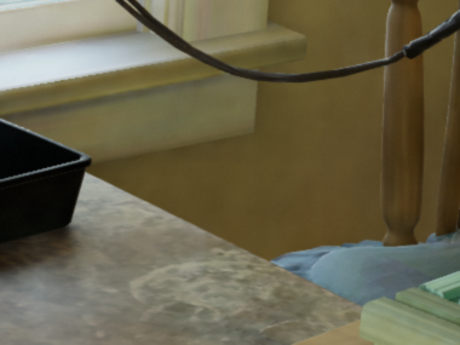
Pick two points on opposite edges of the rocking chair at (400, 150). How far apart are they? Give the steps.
Real size ≈ 3.5 cm
Endpoints: (381, 150), (424, 150)
Size in the image = 424 − 381 = 43 px
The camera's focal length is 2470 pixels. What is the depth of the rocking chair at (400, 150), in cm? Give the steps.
Distance = focal length × real size ÷ size in the image = 2470 × 3.5 ÷ 43 = 201.0 cm
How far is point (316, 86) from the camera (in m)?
2.47
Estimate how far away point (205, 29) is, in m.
2.33
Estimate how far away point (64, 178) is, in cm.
169.9
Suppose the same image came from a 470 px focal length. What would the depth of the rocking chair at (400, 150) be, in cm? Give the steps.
Distance = focal length × real size ÷ size in the image = 470 × 3.5 ÷ 43 = 38.3 cm
